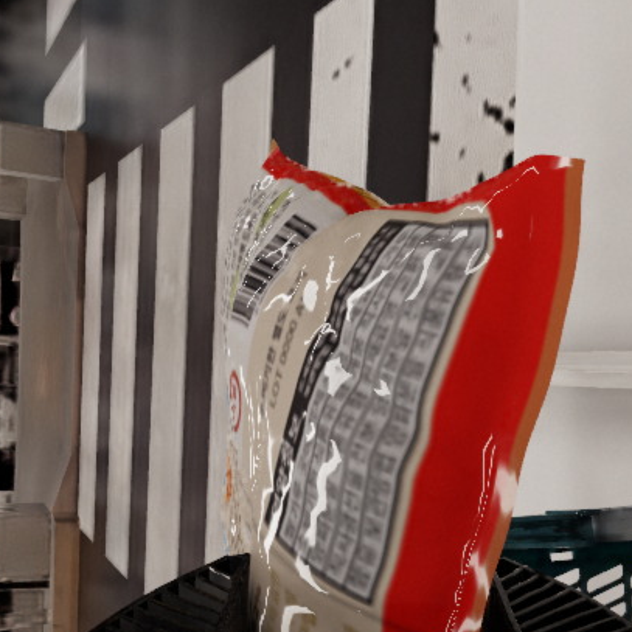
measured distance the snack bag located at (393, 550) to the point at (283, 298) (cm): 6.0
the point at (528, 378) camera depth (cm): 12.8
measured distance the point at (452, 446) to the point at (528, 378) (cm): 1.8
depth of the snack bag located at (393, 550) (cm): 14.5
depth to the point at (586, 443) (cm): 55.8
closer to viewer the point at (500, 353) vs the point at (261, 196): point at (500, 353)
the point at (452, 446) depth value (cm): 14.0
